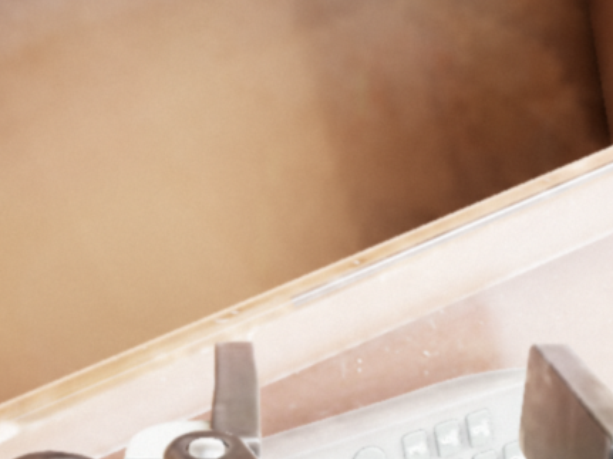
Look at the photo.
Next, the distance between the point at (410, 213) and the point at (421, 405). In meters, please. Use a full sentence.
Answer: As the crow flies, the point at (410, 213) to the point at (421, 405) is 0.155 meters.
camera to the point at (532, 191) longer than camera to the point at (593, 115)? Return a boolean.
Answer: False
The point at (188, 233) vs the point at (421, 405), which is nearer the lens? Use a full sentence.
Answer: Between the point at (188, 233) and the point at (421, 405), the one more in the foreground is the point at (421, 405).
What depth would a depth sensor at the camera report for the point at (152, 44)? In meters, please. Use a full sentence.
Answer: From the lens, the point at (152, 44) is about 0.343 meters away.
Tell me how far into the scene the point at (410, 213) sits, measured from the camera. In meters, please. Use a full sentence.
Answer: The point at (410, 213) sits 0.400 meters from the camera.
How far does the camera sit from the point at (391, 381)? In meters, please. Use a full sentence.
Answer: The point at (391, 381) sits 0.276 meters from the camera.
